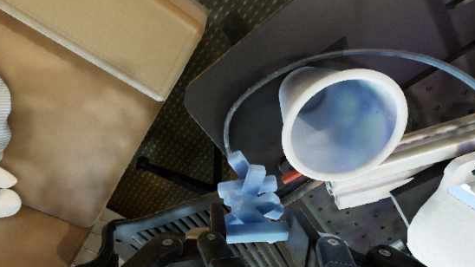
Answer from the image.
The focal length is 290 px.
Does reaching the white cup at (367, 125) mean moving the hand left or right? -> Right.
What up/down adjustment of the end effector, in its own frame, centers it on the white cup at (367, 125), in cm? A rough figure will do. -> Up by 4 centimeters.
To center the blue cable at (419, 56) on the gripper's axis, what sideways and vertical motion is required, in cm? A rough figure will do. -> Right by 14 centimeters, then up by 10 centimeters.
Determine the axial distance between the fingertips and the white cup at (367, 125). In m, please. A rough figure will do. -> 0.09 meters.
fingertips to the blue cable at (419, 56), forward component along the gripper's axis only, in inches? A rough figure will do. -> 4 inches.
